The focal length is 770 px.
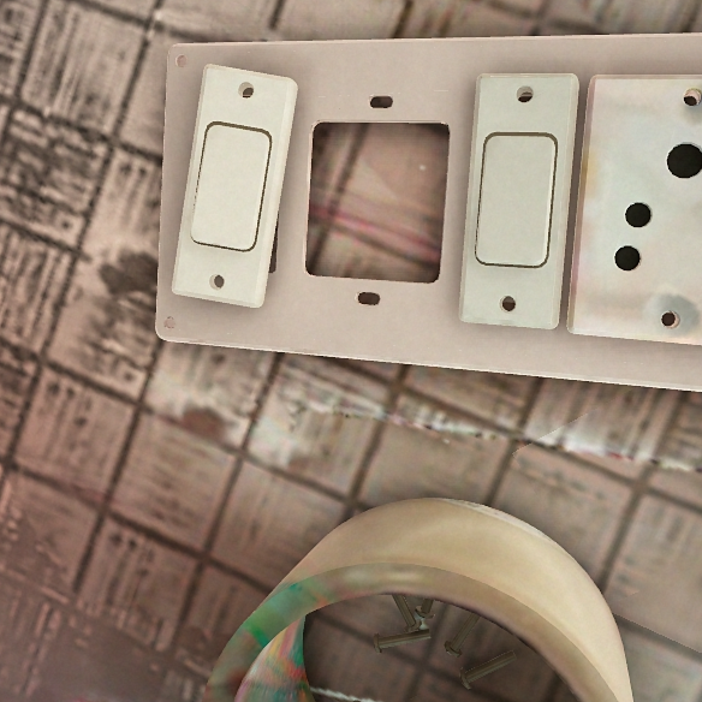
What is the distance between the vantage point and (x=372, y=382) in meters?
0.208

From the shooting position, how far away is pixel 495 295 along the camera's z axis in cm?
17.6

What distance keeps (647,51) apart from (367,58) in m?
0.064

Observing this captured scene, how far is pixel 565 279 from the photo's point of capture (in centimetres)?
17.7

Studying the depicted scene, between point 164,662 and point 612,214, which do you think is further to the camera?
point 164,662

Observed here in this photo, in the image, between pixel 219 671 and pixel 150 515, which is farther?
pixel 150 515

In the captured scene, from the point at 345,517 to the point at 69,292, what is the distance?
0.102m

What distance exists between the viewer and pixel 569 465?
19.8cm

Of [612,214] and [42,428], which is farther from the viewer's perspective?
[42,428]

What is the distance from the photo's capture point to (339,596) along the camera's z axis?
0.529ft

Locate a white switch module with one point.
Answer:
(519, 259)

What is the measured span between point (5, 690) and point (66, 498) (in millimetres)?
65

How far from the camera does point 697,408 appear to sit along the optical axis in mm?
190

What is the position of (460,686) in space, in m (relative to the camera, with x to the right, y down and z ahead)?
(0.030, 0.090, 0.209)

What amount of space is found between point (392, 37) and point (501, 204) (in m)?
0.060

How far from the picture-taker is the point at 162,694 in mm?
229

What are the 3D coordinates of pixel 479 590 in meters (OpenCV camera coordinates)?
(0.025, 0.047, 0.154)

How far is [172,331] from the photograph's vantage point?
0.208 metres
